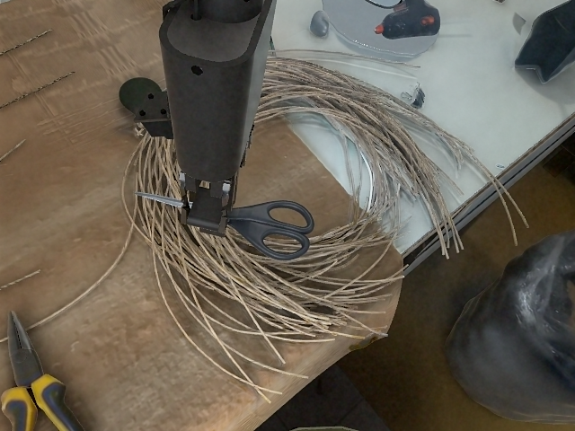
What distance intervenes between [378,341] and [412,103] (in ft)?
2.473

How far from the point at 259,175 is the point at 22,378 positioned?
0.298 m

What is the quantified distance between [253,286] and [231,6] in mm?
267

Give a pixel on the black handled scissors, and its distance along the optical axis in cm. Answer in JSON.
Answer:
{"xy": [246, 221], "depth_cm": 39.0}

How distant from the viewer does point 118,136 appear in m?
0.499

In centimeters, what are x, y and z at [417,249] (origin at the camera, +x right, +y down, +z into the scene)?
(21.2, 5.5, 70.1)

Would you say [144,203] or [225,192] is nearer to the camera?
[225,192]

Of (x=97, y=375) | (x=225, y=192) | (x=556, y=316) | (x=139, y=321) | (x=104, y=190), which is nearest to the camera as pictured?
(x=225, y=192)

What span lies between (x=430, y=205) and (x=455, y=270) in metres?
0.891

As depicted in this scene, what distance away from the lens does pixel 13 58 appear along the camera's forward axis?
1.746 feet

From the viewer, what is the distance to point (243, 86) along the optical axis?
0.206 meters

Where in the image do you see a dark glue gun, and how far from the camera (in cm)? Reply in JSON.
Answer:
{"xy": [395, 23], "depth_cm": 65.1}

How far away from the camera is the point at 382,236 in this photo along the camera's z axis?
479 mm

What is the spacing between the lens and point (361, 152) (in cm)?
54.3

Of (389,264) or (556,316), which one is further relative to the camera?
(556,316)

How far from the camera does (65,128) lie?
0.493 metres

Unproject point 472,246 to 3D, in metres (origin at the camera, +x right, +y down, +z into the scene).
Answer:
(0.588, 0.099, 1.369)

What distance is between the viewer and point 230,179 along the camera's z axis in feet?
0.924

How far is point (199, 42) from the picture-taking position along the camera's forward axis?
0.194m
